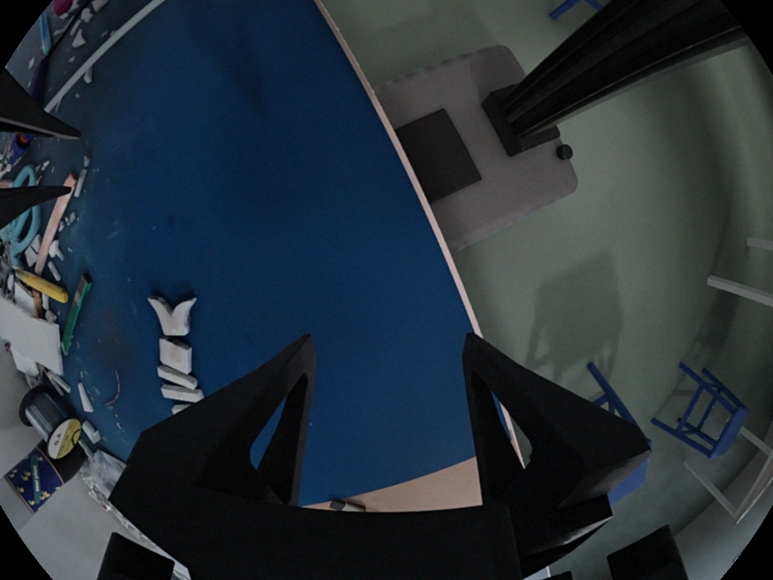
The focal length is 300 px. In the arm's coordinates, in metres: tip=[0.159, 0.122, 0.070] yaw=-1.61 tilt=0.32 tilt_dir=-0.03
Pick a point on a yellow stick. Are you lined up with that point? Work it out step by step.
Yellow stick: at (47, 286)
Where the gripper would land: (388, 304)
Offset right in the picture ≈ -0.328 m
Offset up in the picture ≈ 0.017 m
Picture right, in the arm's axes = (cos(yaw), sin(yaw)) = (cos(-1.61), sin(-1.61)) = (-0.039, -0.999)
Picture up, in the arm's axes = (-sin(yaw), cos(yaw)) = (0.999, -0.039)
Move = offset right · picture right + offset up · picture up = -0.328 · (-0.039, -0.999) + 0.017 · (0.999, -0.039) = (0.030, 0.327) m
Target = tip + move = (0.159, 0.122) + (0.030, 0.327) = (0.189, 0.449) m
Distance to move = √(0.030² + 0.327²) = 0.328 m
Lined up (within 0.02 m)? 0.328 ≥ 0.02, so no
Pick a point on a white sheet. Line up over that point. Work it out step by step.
White sheet: at (45, 341)
Where the gripper would land: (388, 304)
Offset right in the picture ≈ -0.355 m
Offset up in the picture ≈ -0.040 m
Picture right, in the arm's axes = (cos(yaw), sin(yaw)) = (cos(-1.61), sin(-1.61)) = (-0.039, -0.999)
Picture up, in the arm's axes = (-sin(yaw), cos(yaw)) = (0.999, -0.039)
Move = offset right · picture right + offset up · picture up = -0.355 · (-0.039, -0.999) + (-0.040) · (0.999, -0.039) = (-0.026, 0.356) m
Target = tip + move = (0.159, 0.122) + (-0.026, 0.356) = (0.133, 0.478) m
Distance to move = √((-0.026)² + 0.356²) = 0.357 m
Lined up to begin with (within 0.02 m)? 0.357 ≥ 0.02, so no
